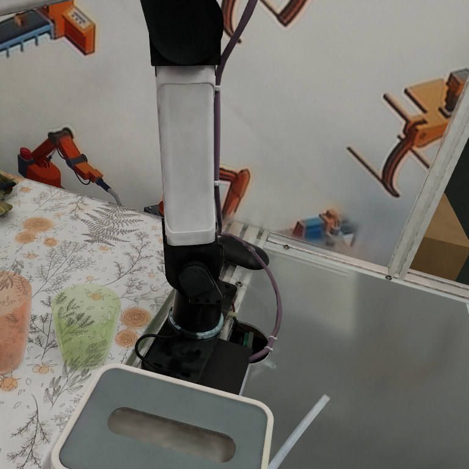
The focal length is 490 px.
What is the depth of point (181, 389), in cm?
48.6
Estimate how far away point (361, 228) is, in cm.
86.9
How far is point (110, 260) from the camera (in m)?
0.750
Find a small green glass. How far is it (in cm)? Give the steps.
Location: (90, 317)
Edge pixels: (86, 283), (86, 370)
Apparent size = 370 - 283 = 87 px
Actual size ≈ 10.0 cm
Depth = focal length × actual size / apparent size = 490 × 10.0 / 87 = 56.3 cm
